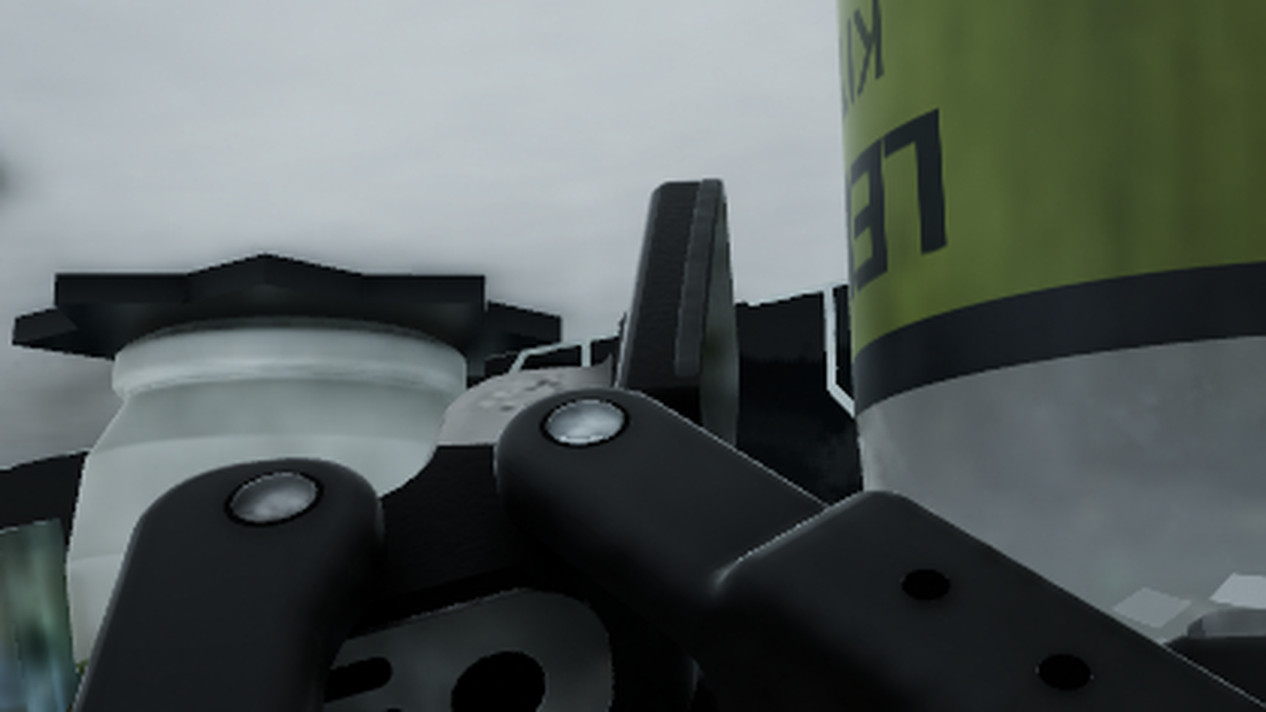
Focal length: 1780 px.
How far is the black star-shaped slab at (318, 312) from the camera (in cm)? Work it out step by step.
True size ~ 14.9 cm
Edge pixels: (54, 304), (563, 321)
Size in the image = sqrt((563 - 54)**2 + (321 - 304)**2) = 509 px
Depth = focal length * true size / size in the image = 1780 * 14.9 / 509 = 52.1 cm
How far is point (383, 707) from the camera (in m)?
0.11
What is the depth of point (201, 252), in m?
0.47
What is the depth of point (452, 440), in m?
0.12
